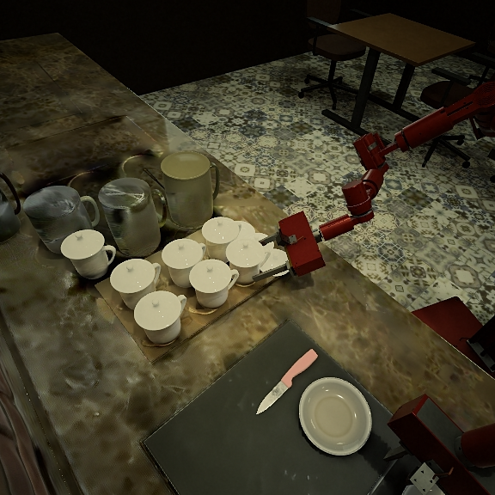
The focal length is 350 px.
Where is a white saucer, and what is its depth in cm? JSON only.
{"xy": [334, 417], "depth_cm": 71.5}
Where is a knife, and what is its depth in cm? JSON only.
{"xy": [266, 403], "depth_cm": 72.4}
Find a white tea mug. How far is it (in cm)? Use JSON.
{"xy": [91, 265], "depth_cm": 85.8}
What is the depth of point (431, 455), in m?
0.50
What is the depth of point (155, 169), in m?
1.24
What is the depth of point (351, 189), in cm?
82.0
